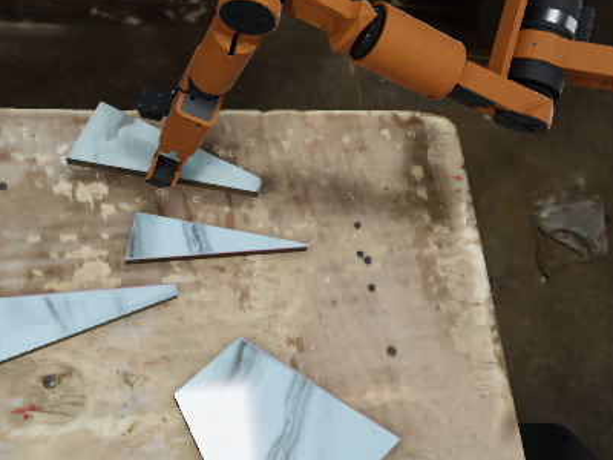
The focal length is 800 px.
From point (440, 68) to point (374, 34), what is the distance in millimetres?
70

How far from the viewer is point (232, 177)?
36.89 inches

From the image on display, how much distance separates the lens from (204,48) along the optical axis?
69.4 cm

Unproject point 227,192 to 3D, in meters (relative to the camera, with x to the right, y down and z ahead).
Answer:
(-0.094, -0.045, 0.947)

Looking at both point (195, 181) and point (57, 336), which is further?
point (195, 181)

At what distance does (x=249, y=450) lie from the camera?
872mm

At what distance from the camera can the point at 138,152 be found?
3.033 ft

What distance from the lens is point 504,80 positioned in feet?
2.470

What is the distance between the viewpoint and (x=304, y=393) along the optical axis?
90.6cm

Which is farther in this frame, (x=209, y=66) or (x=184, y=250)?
(x=184, y=250)

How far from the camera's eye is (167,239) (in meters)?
0.935

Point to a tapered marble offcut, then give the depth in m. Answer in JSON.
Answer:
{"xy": [161, 232], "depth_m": 0.937}

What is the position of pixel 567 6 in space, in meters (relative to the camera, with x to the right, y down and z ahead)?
(0.257, -0.219, 0.779)

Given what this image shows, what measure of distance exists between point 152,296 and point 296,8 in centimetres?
38.6

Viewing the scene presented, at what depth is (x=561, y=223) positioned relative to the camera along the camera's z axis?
82.33 inches

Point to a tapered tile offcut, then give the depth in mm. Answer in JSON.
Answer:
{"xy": [55, 313], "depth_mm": 879}

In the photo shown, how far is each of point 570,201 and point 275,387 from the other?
145.0cm

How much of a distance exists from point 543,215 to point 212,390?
1422 mm

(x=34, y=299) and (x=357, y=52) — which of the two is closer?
(x=357, y=52)

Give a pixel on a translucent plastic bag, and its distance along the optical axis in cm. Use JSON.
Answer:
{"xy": [572, 224], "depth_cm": 209.7}
